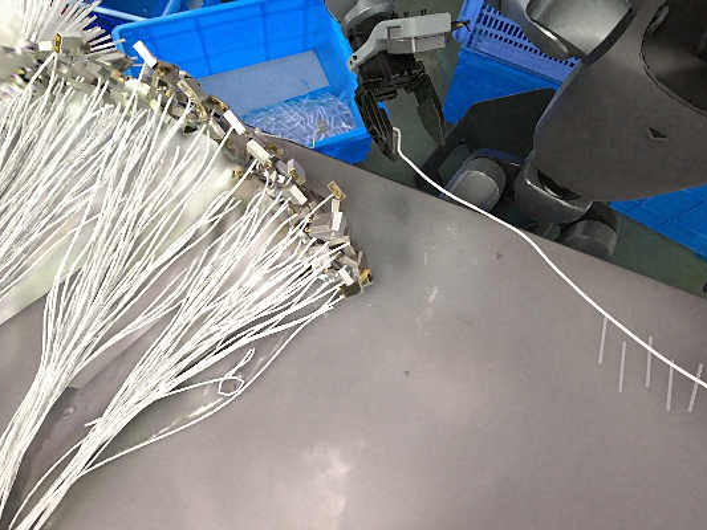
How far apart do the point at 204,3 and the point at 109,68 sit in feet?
4.23

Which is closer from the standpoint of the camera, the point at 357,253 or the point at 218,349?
the point at 218,349

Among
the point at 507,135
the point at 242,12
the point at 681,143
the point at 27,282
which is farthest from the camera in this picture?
the point at 507,135

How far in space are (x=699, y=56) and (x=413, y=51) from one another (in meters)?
0.27

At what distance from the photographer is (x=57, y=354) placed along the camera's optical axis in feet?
1.82

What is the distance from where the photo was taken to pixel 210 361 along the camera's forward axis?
0.63 metres

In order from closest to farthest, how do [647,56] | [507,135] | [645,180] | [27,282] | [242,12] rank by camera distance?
[647,56]
[645,180]
[27,282]
[242,12]
[507,135]

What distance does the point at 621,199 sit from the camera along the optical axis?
2.130ft

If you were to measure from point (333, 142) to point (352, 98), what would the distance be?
22.3 cm

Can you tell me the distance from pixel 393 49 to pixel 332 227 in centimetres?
23.0

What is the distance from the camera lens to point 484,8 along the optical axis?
1.26m

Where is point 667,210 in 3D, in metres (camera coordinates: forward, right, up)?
(1.494, 1.052, 0.185)

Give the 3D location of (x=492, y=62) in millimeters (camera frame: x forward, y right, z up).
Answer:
(1366, 427, 622)

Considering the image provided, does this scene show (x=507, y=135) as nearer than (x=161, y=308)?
No

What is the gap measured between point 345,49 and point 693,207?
47.27 inches

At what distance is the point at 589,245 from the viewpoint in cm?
81.6

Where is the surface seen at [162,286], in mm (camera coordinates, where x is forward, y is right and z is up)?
(620, -269, -31)

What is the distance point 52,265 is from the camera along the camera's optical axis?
25.19 inches

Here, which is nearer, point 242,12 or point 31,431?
point 31,431

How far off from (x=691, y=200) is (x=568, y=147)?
114.2 centimetres

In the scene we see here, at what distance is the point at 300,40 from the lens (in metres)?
1.25

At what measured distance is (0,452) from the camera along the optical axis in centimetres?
54.8

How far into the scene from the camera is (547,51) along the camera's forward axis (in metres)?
0.49
